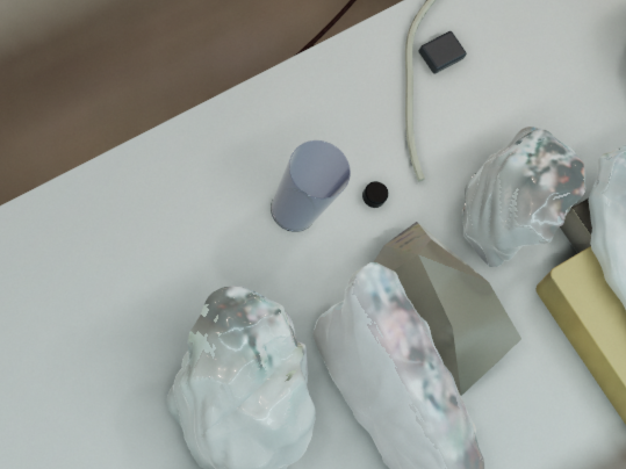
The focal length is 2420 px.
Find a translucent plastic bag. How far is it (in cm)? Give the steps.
Pixel: (511, 196)
Edges: (475, 250), (567, 145)
Apparent span = sqrt((567 - 475)**2 + (250 - 145)**2) = 140 px
True span ~ 16.7 cm
Distance = focal length * true span / apparent span = 2420 * 16.7 / 140 = 288.7 cm
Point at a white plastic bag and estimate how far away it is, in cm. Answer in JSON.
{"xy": [400, 391], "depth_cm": 264.6}
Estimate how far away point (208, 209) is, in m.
2.816
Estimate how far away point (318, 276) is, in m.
2.815
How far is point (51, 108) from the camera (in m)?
3.639
